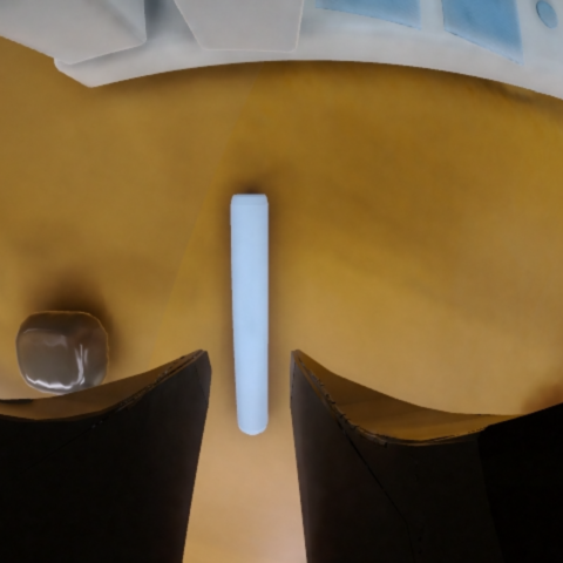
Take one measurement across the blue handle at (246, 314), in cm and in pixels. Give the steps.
Physical size: about 1.3 cm
Edges: (232, 314), (267, 314)
Apparent size = 267 - 232 = 35 px
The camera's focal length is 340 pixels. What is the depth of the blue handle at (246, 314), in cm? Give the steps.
Distance from the camera = focal length * physical size / apparent size = 340 * 1.3 / 35 = 12.6 cm
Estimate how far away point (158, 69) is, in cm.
10.5
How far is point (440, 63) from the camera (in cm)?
10.0
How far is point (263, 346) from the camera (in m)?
0.132
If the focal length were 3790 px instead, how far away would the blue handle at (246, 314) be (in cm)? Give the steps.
Distance from the camera = focal length * physical size / apparent size = 3790 * 1.3 / 35 = 140.8 cm
